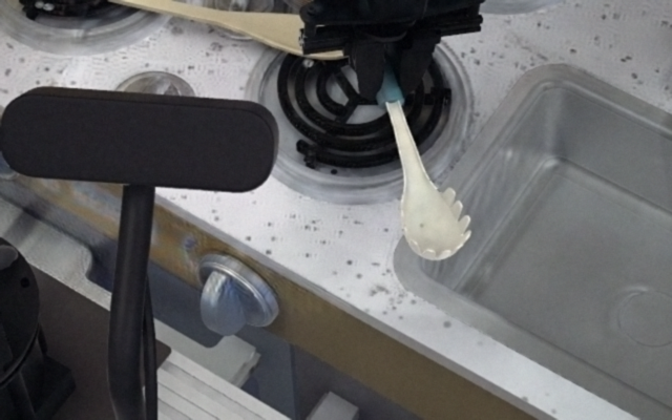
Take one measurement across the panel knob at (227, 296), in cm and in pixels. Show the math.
True span ~ 3.1 cm
Edges: (200, 307), (248, 288)
Span in pixels = sqrt((248 - 200)**2 + (307 - 288)**2) = 52 px
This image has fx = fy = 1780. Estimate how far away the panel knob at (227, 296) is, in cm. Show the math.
Distance from the camera = focal length * true span / span in pixels = 1780 * 3.1 / 52 = 106.1 cm
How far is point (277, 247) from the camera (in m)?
1.00
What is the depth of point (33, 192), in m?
1.15
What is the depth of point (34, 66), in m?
1.08
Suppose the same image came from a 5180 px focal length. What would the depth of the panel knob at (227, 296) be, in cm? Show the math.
Distance from the camera = focal length * true span / span in pixels = 5180 * 3.1 / 52 = 308.8 cm
